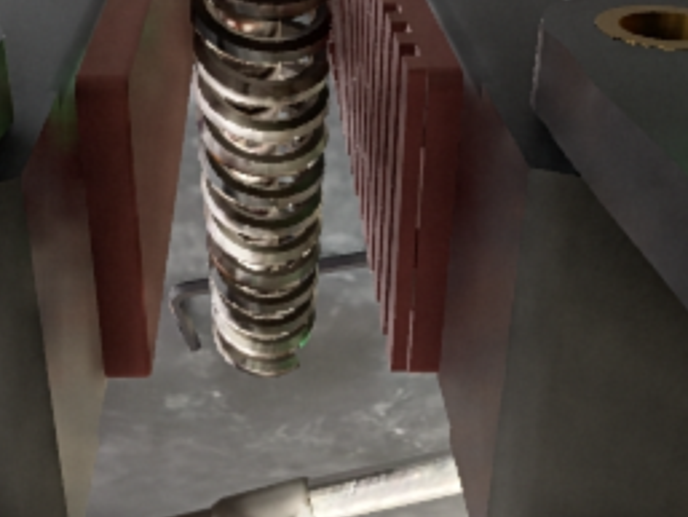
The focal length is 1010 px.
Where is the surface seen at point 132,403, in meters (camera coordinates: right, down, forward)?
(-0.058, 0.039, 0.274)

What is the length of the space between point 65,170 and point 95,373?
0.015 metres

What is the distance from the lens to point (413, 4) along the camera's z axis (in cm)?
6.7

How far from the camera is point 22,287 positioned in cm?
4.4

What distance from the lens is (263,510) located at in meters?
0.241

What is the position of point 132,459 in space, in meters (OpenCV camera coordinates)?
(-0.064, 0.060, 0.301)

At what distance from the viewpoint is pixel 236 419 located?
0.932 feet

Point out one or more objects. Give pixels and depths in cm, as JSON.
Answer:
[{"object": "coil spring", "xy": [242, 135], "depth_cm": 11.8}]

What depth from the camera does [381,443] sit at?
300 millimetres

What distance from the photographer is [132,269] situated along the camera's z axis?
61 mm

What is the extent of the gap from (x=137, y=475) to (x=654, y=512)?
10.77 inches

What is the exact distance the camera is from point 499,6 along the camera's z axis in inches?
2.50

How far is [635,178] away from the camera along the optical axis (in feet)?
0.121

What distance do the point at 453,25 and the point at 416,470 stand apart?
0.189 meters
